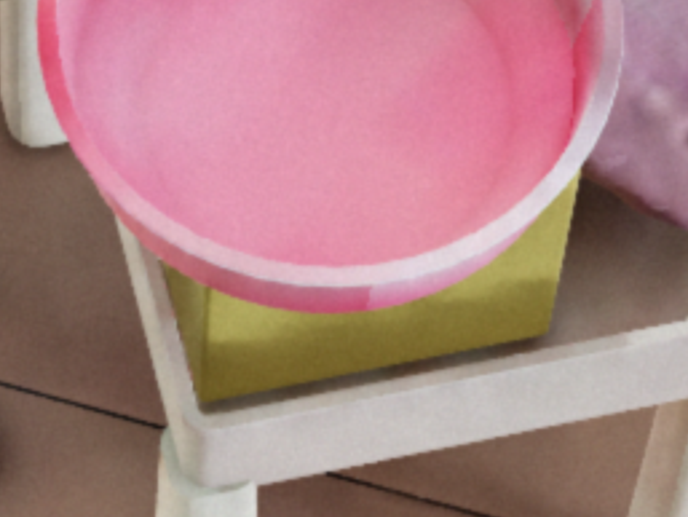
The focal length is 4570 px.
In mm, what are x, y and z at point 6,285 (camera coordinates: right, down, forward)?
(-210, 17, 2853)

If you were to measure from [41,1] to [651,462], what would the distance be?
0.551m

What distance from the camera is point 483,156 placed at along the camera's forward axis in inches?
89.42

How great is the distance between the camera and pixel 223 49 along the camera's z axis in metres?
2.292

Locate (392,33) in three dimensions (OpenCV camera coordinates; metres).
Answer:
(0.024, -0.113, 2.301)

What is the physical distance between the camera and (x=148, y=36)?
2.291m

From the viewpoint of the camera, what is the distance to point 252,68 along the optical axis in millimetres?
2288

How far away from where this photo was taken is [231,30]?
2.297 meters

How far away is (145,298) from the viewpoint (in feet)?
7.923

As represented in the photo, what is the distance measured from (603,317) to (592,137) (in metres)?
0.319

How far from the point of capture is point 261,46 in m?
2.294

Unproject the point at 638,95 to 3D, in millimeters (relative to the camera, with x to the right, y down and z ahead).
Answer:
(155, -86, 2396)

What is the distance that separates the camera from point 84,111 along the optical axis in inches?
88.35

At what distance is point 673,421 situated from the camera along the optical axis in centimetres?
250.8

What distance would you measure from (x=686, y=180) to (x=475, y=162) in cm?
16.1
